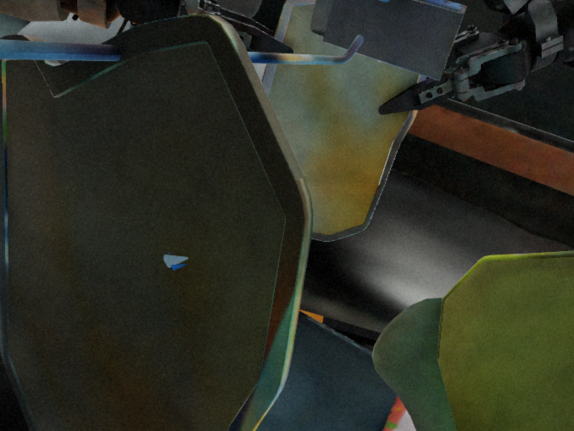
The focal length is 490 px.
**Estimate depth: pixel (482,429). Give it in inches. No need to be exact.**
7 in.

**How far from the camera would you say pixel (204,316) is (inches)? No need to be exact.**
6 in.

**What's the camera's distance to pixel (282,280) (inches)? No need to be exact.**
5 in.

**Between pixel (482,429) and pixel (504,51), how far is it (inches)? No need to be exact.**
13 in.

**Please give distance of pixel (282,280) from pixel (521,57). Give it in inches. No need to be exact.**
14 in.

**Looking at this photo, is pixel (504,51) or pixel (242,99) farther from where the picture was taken?**
Pixel (504,51).

